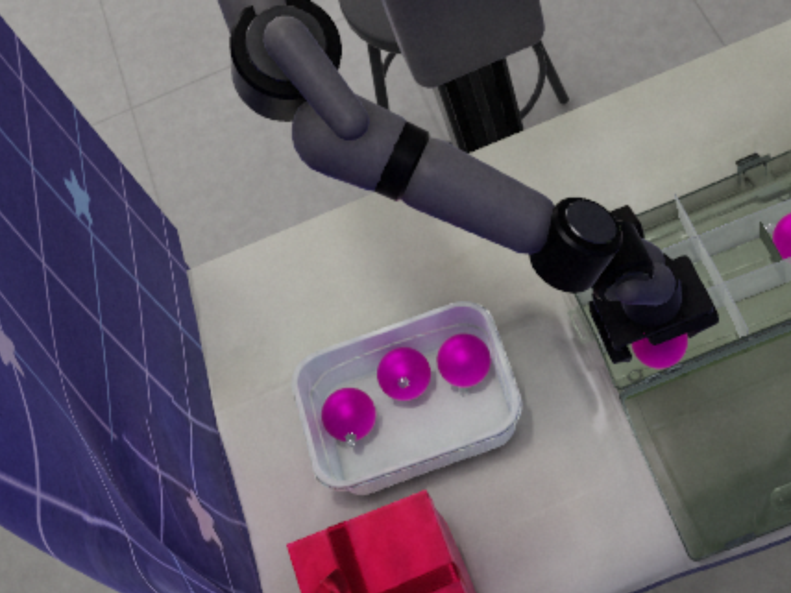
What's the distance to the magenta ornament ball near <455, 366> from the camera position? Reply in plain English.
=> It's about 3.9 ft away.
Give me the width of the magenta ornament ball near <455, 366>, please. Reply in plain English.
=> Something like 0.2 ft.
